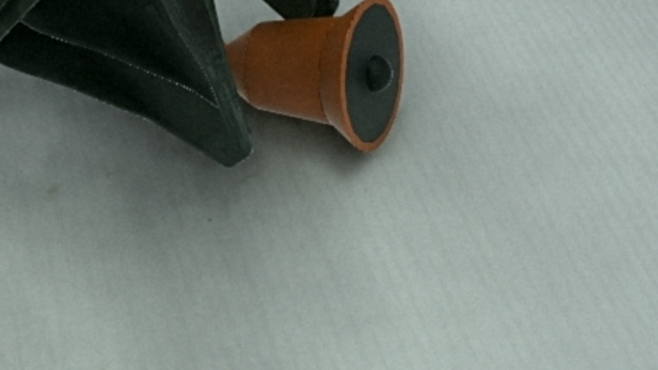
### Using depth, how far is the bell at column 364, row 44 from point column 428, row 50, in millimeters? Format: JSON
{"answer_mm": 63}

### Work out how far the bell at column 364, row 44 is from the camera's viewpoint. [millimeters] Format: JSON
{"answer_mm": 481}

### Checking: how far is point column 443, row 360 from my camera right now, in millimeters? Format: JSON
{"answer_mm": 432}

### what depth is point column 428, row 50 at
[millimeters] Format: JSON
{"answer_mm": 541}

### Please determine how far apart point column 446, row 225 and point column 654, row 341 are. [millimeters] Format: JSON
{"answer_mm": 68}

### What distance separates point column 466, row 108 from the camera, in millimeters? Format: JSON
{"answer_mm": 517}

